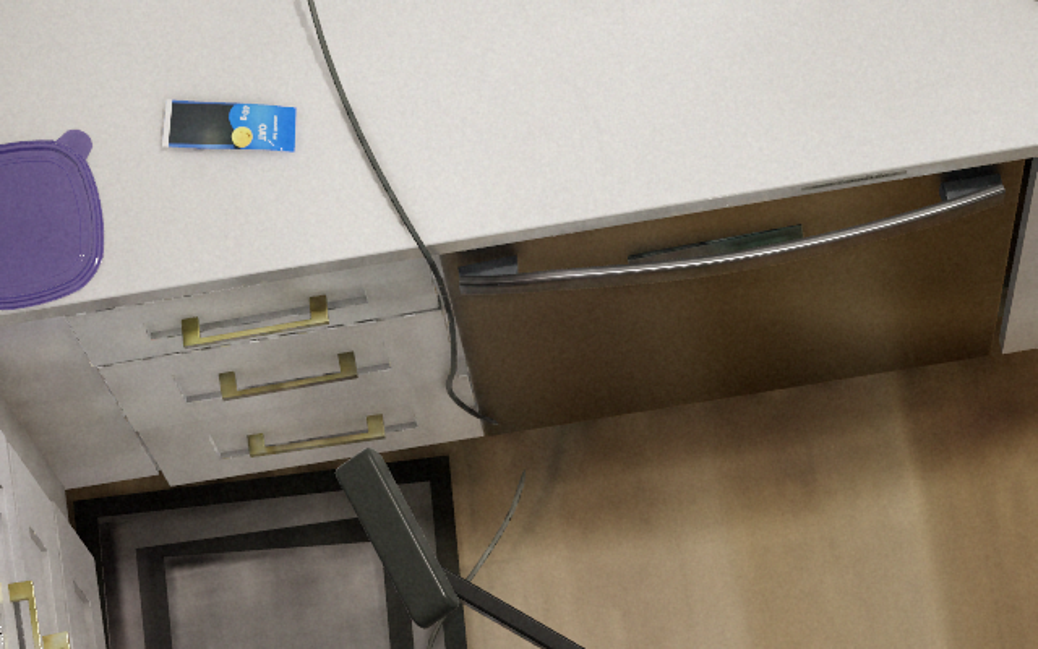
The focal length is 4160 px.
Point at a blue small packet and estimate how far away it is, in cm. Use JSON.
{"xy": [221, 120], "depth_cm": 417.3}
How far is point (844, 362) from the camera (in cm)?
481.9
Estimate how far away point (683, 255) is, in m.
4.314
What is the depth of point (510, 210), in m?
4.138
